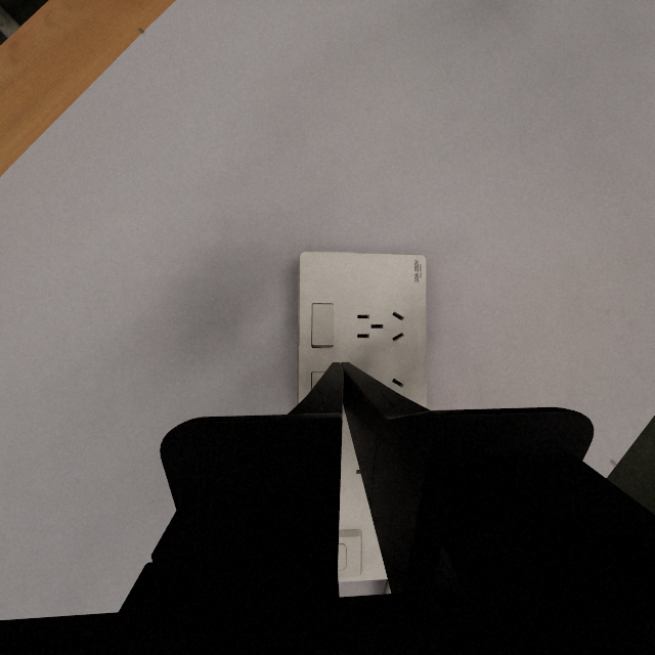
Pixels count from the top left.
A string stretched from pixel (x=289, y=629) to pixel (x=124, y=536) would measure 22 cm.
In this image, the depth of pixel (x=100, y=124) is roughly 15 cm.
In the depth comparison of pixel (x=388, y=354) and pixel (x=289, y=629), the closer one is pixel (x=289, y=629).
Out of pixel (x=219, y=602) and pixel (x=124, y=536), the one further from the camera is pixel (x=124, y=536).
